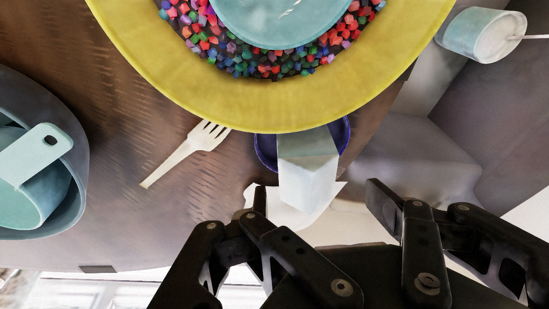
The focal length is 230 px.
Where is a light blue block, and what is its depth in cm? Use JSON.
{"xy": [309, 173], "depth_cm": 17.0}
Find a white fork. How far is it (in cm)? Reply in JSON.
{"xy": [207, 144], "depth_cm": 22.1}
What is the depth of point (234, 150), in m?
0.24
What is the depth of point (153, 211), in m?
0.30
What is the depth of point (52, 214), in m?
0.22
